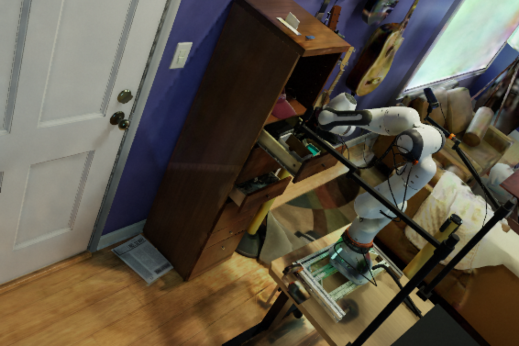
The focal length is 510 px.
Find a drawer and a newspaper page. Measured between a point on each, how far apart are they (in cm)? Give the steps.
Drawer: at (291, 166), depth ≈ 219.3 cm
Newspaper page: at (151, 263), depth ≈ 274.6 cm
Gap in the image plane ≈ 91.8 cm
Depth gap = 274.6 - 219.3 = 55.3 cm
Distance = √(gap in the image plane² + depth gap²) = √(91.8² + 55.3²) = 107.2 cm
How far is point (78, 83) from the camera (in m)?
1.831
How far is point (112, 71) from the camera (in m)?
1.911
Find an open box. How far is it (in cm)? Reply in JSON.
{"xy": [306, 154], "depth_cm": 226.1}
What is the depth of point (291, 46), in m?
2.004
